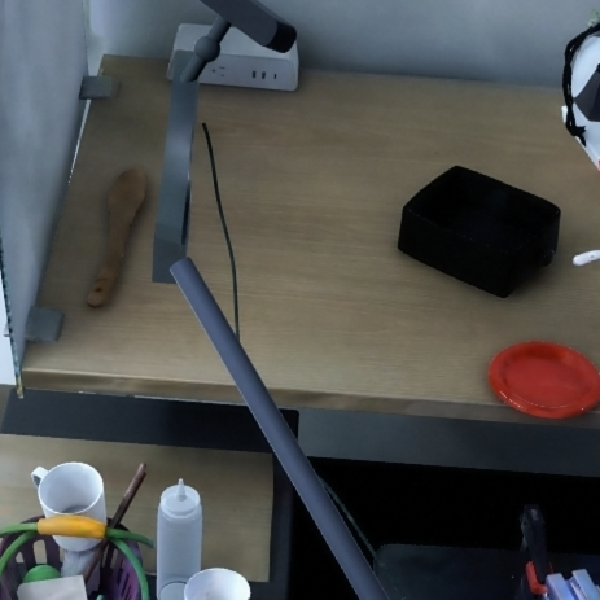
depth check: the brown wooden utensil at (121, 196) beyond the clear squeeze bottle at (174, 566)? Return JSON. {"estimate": true}
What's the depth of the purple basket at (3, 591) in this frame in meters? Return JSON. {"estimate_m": 1.97}
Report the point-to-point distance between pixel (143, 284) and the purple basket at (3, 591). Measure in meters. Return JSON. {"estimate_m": 0.44}
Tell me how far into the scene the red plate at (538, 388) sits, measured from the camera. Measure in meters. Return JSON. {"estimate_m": 2.08}
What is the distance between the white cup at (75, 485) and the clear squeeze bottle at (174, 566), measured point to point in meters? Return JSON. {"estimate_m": 0.15}
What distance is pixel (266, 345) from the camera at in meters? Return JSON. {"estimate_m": 2.12}
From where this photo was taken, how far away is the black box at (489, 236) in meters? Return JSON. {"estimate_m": 2.31}
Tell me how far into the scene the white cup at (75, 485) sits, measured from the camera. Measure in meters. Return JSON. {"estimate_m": 2.04}
